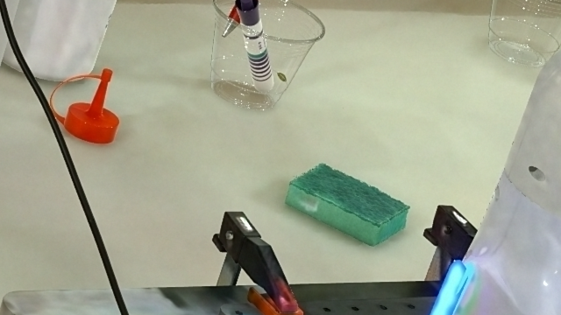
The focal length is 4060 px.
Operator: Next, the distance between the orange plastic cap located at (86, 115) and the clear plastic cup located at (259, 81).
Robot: About 0.6 feet, straight-line.
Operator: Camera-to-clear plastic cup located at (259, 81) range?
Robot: 10.7 feet from the camera.
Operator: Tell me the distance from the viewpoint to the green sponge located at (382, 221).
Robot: It's 10.2 feet away.
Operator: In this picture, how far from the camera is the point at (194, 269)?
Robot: Close to 9.8 feet.
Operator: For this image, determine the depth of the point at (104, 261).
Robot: Estimated at 7.9 feet.
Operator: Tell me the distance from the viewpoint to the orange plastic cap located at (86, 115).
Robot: About 10.3 feet from the camera.
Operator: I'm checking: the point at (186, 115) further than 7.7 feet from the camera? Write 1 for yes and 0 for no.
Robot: 1
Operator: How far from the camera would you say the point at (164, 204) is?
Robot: About 10.1 feet.
